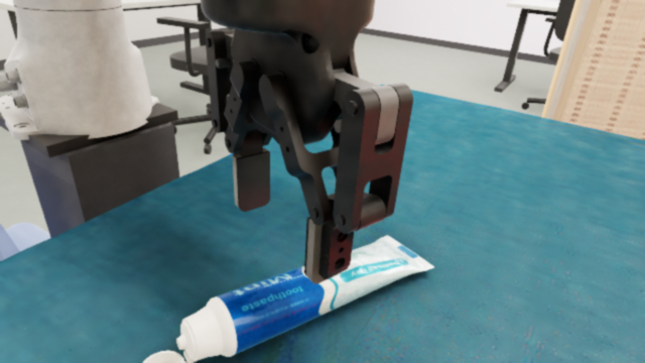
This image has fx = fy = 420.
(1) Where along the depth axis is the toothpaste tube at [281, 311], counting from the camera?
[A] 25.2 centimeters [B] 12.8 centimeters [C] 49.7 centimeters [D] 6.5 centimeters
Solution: A
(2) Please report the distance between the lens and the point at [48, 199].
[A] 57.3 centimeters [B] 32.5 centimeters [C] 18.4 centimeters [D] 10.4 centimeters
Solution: A
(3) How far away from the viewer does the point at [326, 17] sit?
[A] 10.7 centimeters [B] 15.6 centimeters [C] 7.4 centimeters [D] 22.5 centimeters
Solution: B
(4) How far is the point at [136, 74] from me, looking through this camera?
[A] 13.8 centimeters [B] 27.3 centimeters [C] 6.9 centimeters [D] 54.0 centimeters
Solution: D
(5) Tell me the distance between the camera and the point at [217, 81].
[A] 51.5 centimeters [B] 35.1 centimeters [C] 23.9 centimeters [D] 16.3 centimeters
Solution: C
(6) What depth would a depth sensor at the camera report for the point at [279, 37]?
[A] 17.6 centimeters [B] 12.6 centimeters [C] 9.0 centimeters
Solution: A
